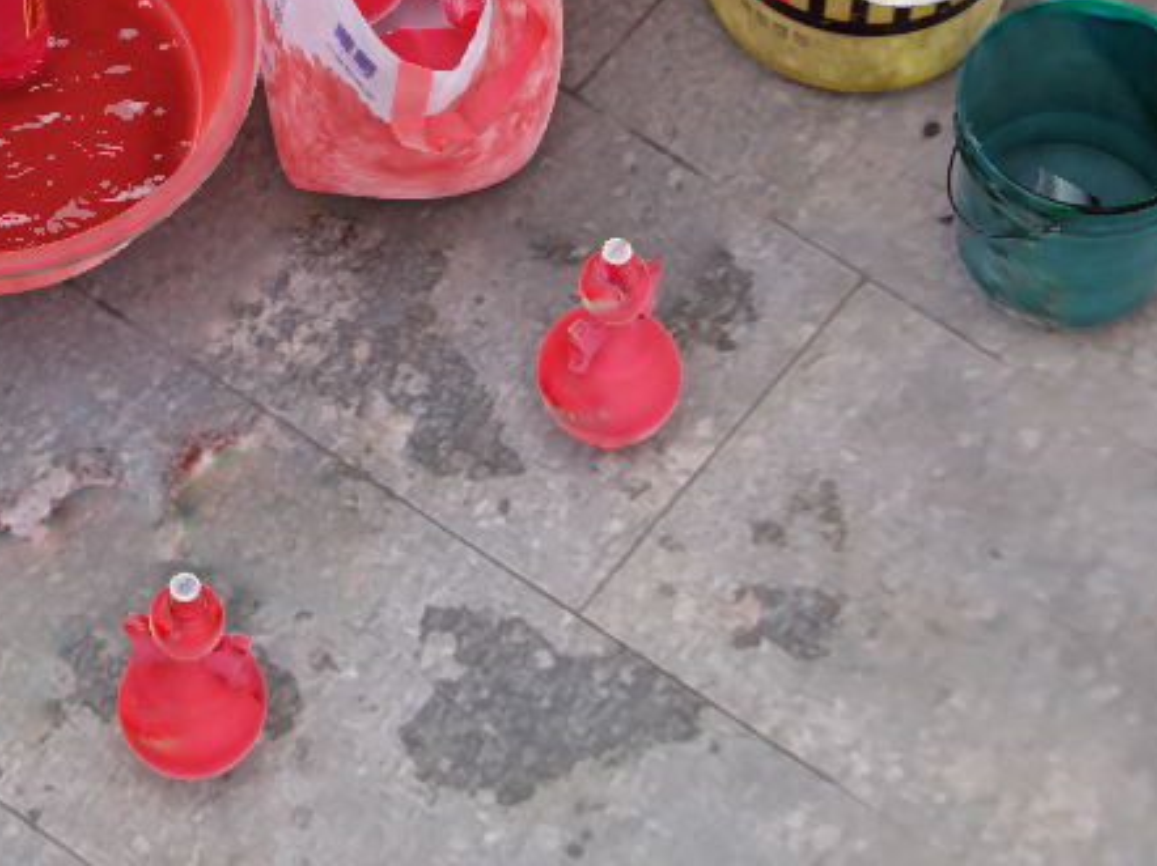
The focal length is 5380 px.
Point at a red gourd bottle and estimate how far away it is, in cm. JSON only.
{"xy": [184, 702], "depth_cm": 408.1}
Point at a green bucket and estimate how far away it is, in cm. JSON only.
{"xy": [1082, 171], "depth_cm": 451.9}
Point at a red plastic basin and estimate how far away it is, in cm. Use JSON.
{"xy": [24, 197], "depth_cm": 440.5}
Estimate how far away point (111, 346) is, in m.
4.385
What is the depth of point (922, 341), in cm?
442.1
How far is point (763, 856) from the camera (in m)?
4.152
